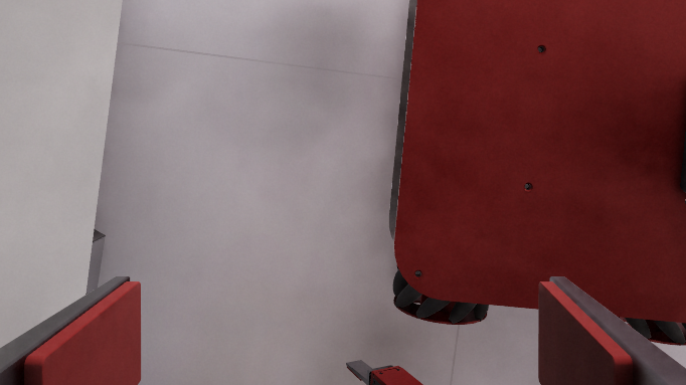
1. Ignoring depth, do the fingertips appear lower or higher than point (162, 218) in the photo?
Lower.
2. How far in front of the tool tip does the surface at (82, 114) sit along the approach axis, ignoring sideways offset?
241 mm forward.
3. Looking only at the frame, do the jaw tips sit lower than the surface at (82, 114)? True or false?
True.
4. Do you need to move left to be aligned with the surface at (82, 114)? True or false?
True.
